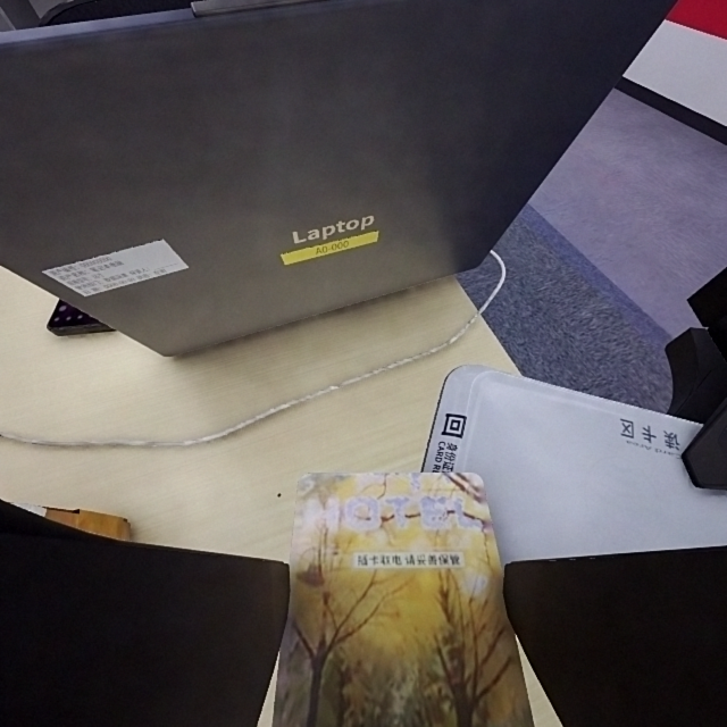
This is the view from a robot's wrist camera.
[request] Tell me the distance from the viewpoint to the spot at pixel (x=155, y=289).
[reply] ~21.7 centimetres
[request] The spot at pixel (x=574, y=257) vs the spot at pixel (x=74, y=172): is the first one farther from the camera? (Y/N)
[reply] Y
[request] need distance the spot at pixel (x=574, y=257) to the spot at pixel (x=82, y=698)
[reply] ~179.0 centimetres
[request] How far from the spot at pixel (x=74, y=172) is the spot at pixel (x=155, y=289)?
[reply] ~9.2 centimetres
